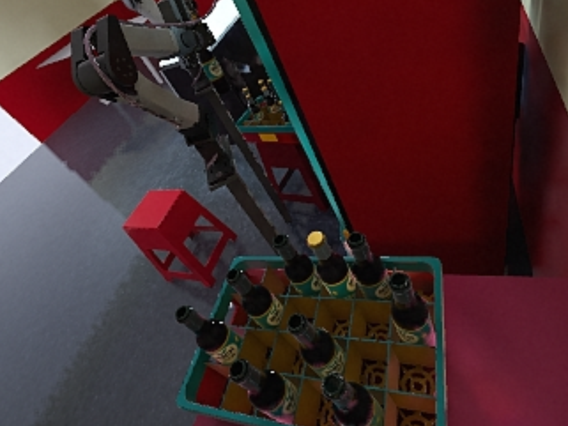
**Question:** Of the red stool at (174, 216) and the spot at (122, 32), which one is farther from the camera?
**Answer:** Farther: the red stool at (174, 216)

**Question:** how far away is the dark glass bottle at (278, 407) from the camera in this shot
**Answer:** 1.6 feet from the camera.

**Question:** So how far is the dark glass bottle at (278, 407) from the red stool at (174, 216)?
**Answer:** Somewhere around 4.6 feet.

**Question:** does the spot at (351, 156) sit further than 5.2 feet away from the lens
**Answer:** No

**Question:** Find how much deeper the spot at (280, 163) is than the spot at (416, 200) in this image.
**Answer:** I'd say 2.4 feet.

**Question:** distance from camera to the spot at (197, 306)?
**Answer:** About 6.2 feet from the camera.

